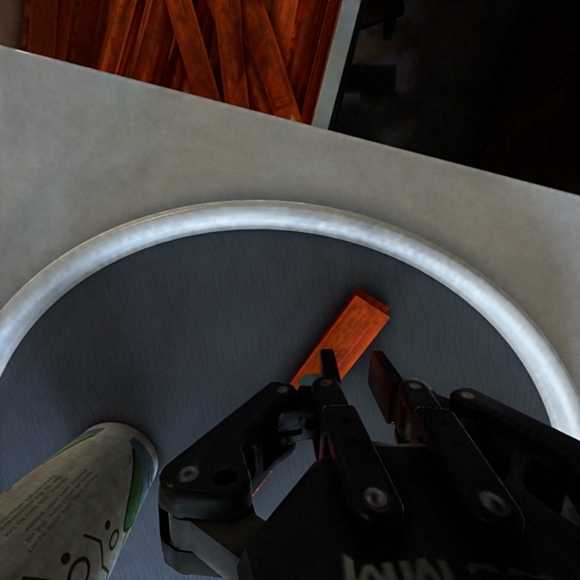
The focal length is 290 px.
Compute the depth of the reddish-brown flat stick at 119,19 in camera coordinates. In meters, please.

Somewhere near 0.287 m.

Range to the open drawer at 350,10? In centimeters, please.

Approximately 22.4 cm.

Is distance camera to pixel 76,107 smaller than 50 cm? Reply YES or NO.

YES.

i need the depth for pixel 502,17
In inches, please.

Maybe 34.8 in.

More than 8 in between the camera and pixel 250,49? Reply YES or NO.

YES.

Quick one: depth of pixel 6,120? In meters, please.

Maybe 0.185 m.

